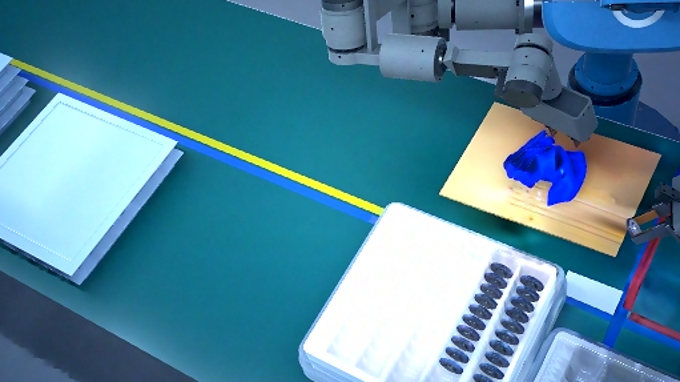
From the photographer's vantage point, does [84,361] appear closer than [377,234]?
No

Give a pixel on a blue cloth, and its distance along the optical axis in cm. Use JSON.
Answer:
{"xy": [572, 175], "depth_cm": 154.5}

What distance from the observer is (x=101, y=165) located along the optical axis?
1.698 meters

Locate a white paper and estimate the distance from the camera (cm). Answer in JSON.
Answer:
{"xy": [588, 288], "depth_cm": 144.6}

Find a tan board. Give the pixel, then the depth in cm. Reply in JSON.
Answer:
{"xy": [604, 222], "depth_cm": 151.1}

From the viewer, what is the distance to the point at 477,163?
163.1 cm

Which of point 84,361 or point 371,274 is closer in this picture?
point 371,274

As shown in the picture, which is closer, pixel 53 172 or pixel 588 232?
pixel 588 232

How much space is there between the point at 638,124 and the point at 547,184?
78.4 centimetres

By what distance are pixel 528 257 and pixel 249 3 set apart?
2.091 metres

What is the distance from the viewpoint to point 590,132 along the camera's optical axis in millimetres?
1395

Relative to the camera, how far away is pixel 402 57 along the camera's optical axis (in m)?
1.291

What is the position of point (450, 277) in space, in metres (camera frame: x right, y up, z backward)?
(0.192, -0.151, -1.413)

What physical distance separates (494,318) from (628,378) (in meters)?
0.223

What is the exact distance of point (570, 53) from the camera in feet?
9.062

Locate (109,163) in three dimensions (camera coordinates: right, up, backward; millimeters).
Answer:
(-482, 59, -1699)

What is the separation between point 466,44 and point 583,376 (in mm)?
1769

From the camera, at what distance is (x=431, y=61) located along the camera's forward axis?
1273 mm

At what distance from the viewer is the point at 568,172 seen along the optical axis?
1.539 meters

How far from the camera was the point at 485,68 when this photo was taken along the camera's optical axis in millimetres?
1259
